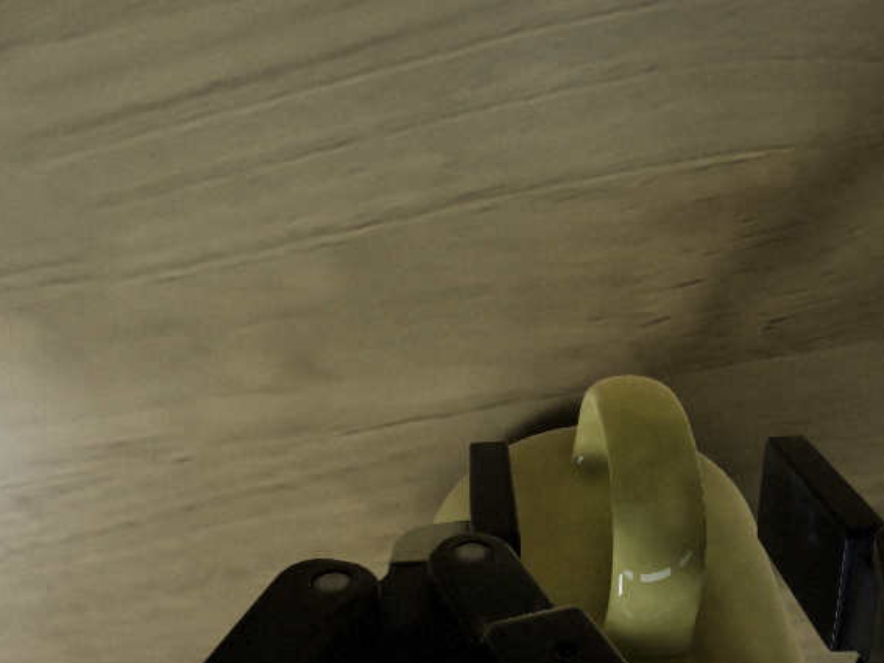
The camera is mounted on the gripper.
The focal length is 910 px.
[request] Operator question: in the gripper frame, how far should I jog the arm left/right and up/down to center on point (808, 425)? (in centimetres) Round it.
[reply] right: 5 centimetres and down: 1 centimetre
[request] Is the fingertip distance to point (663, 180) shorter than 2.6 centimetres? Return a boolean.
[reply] false
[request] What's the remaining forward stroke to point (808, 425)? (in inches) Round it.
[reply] 2 inches
